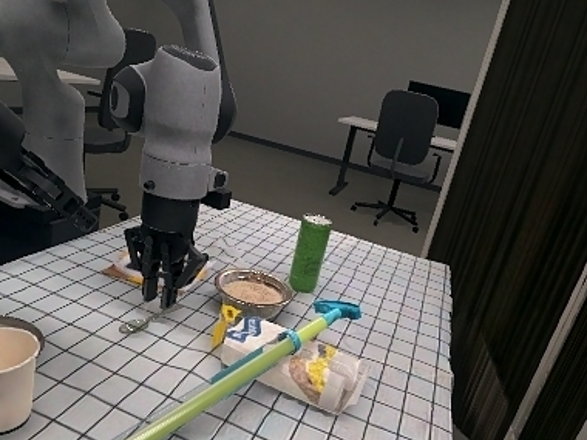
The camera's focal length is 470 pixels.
**I'm trying to figure out if the green drink can at pixel (x=311, y=236) or pixel (x=501, y=82) is closer to the camera. Which?**
green drink can at pixel (x=311, y=236)

**Estimate depth: pixel (x=37, y=141). In millimeters, please. Just the number.**
926

**Relative to the camera, is pixel (x=552, y=298) nearer than pixel (x=118, y=116)? Answer yes or no.**
no

**Length of the straight line joining pixel (x=207, y=195) and the green drink can at pixel (x=311, y=236), in millimeters? Just the number.**
234

**Camera distance of pixel (x=456, y=275), in millimeters? Just the number.**
1407

**Estimate the camera's range to pixel (x=149, y=252). In millimeters, please. Just the number.**
654

**Estimate the distance from the camera to pixel (x=207, y=195). In millimeters, please. Just the number.**
678

